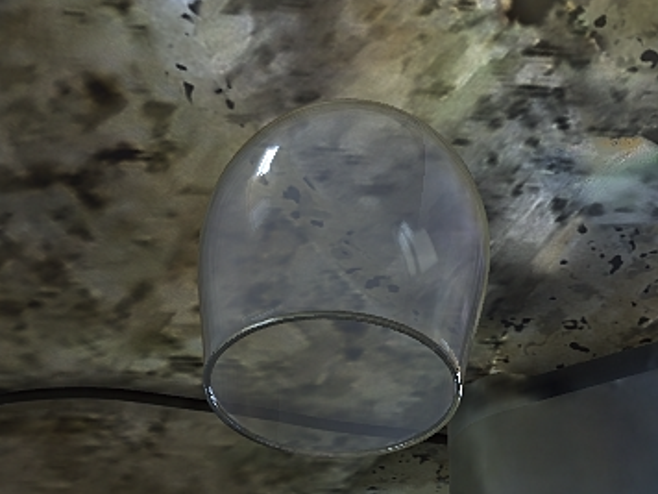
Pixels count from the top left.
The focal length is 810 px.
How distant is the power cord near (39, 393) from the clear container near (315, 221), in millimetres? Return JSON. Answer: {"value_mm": 231}
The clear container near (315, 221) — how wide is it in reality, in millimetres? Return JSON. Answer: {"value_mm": 78}
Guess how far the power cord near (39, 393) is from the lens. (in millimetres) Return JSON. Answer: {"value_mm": 356}
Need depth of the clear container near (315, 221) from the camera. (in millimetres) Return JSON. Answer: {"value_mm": 202}
